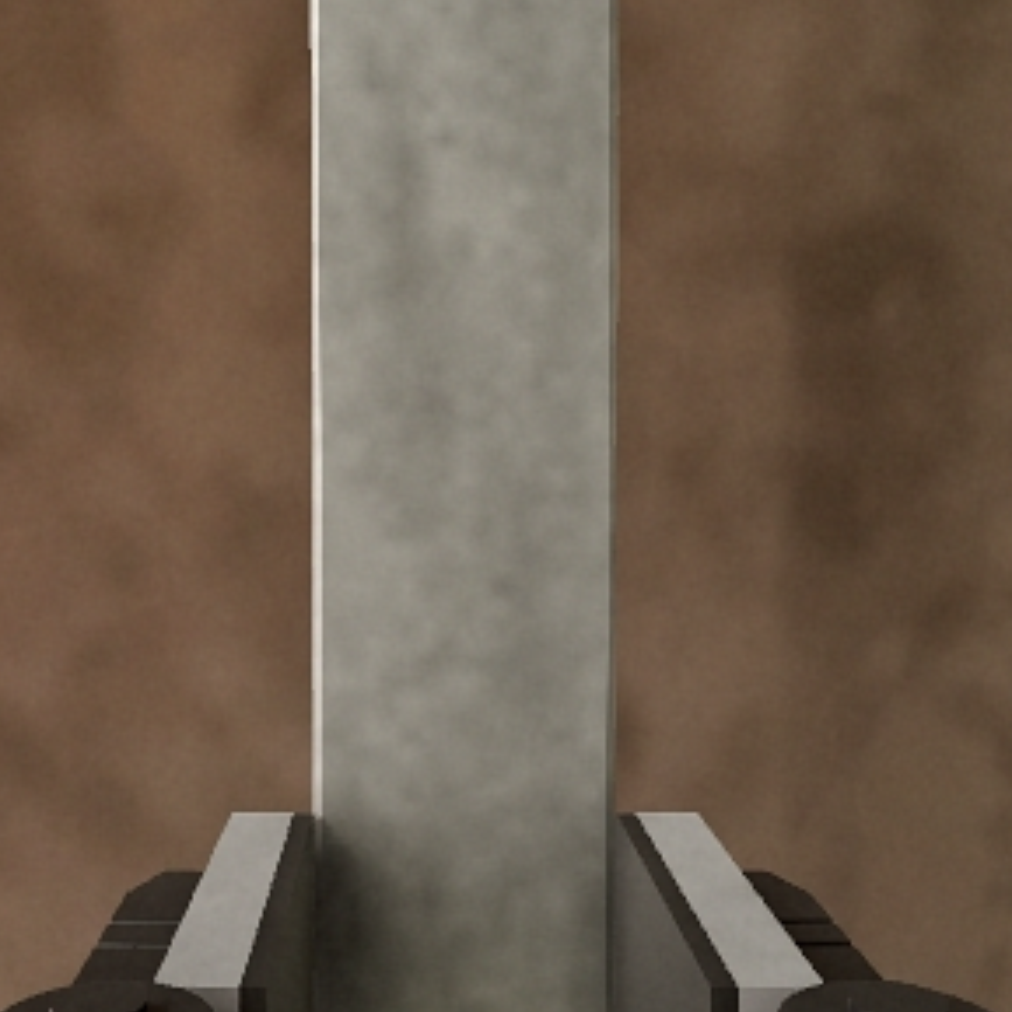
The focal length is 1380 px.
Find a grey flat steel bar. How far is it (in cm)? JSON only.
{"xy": [411, 313], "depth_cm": 11.0}
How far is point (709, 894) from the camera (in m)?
0.093
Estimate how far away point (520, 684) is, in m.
0.111
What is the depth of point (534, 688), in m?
0.111
